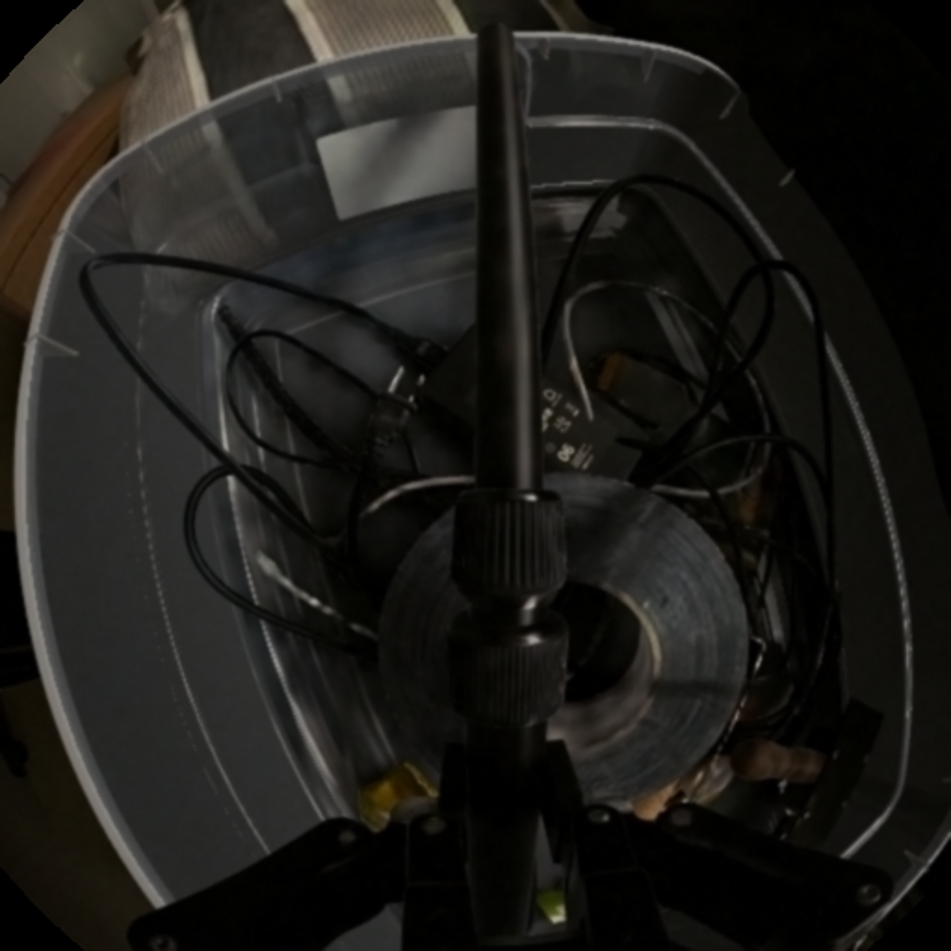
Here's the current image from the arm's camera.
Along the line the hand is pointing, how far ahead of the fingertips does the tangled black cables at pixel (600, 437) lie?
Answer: ~8.1 cm
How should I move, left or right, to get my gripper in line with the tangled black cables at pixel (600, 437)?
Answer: Right
